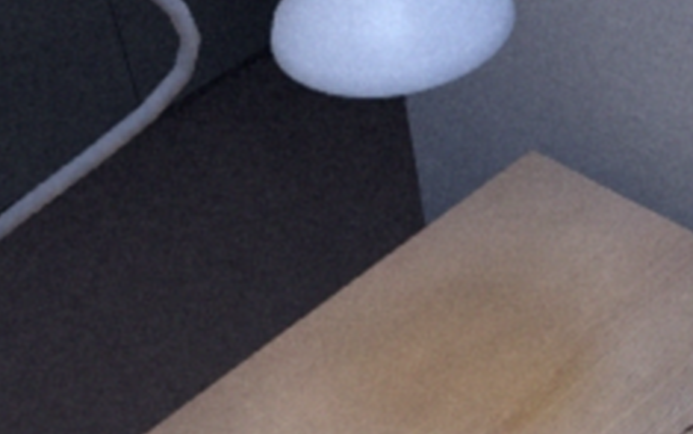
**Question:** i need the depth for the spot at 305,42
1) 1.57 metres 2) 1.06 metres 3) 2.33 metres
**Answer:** 2) 1.06 metres

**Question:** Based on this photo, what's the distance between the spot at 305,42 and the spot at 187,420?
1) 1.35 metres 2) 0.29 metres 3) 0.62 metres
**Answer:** 3) 0.62 metres

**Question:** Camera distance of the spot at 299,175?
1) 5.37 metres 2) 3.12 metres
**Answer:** 2) 3.12 metres

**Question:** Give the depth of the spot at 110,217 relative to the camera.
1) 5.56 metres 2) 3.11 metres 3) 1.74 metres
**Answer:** 2) 3.11 metres

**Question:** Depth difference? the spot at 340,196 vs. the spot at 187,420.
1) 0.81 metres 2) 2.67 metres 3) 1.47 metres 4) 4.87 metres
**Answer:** 3) 1.47 metres

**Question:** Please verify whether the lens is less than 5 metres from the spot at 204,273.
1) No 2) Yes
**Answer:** 2) Yes

